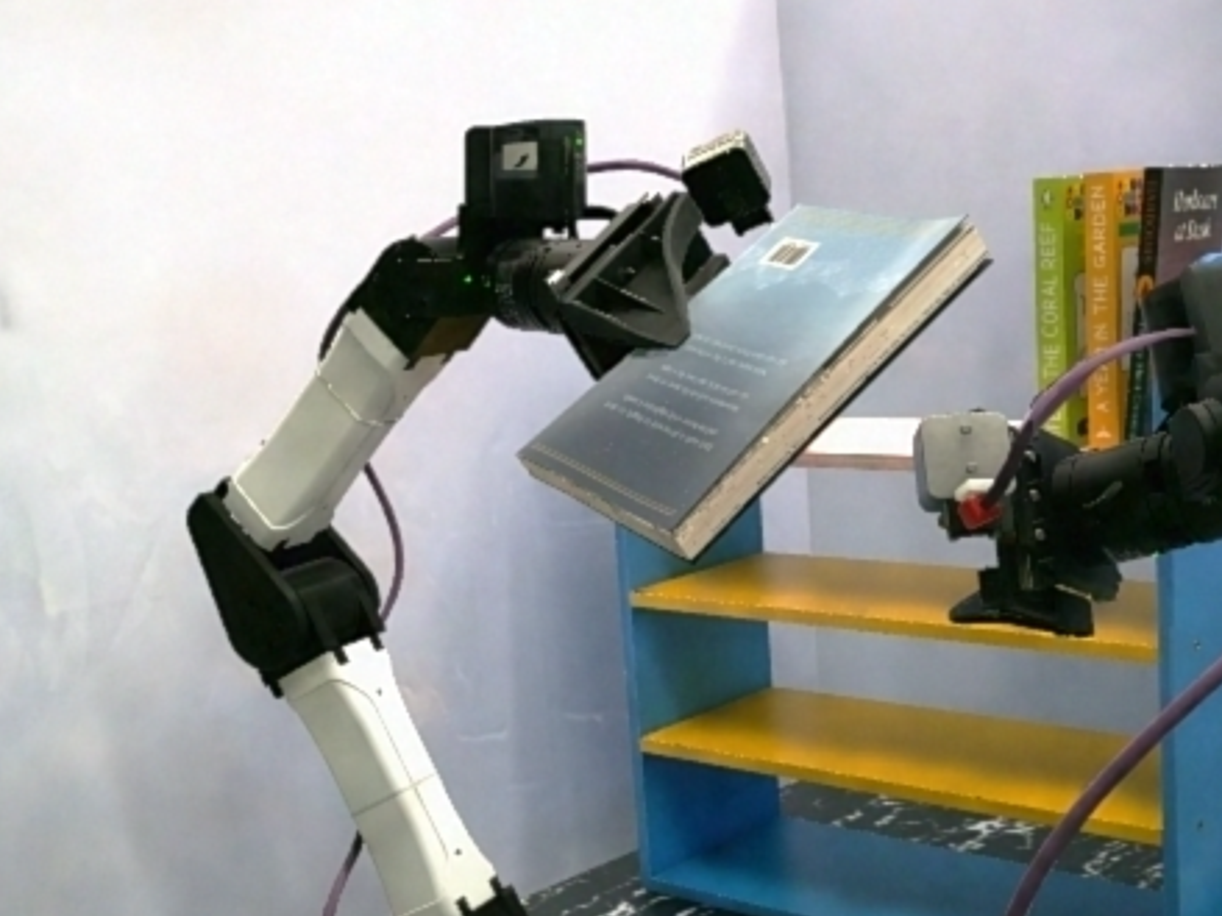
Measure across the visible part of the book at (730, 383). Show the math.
Physical size ~ 21.5 cm
Edge pixels: (601, 513), (897, 217)
Size in the image = sqrt((897 - 601)**2 + (513 - 217)**2) = 419 px
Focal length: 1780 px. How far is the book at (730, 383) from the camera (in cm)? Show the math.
Distance = focal length * physical size / size in the image = 1780 * 21.5 / 419 = 91.3 cm
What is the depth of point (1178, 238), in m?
1.223
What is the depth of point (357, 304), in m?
1.101
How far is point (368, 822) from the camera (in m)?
1.180
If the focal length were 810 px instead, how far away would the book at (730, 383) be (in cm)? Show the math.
Distance = focal length * physical size / size in the image = 810 * 21.5 / 419 = 41.6 cm
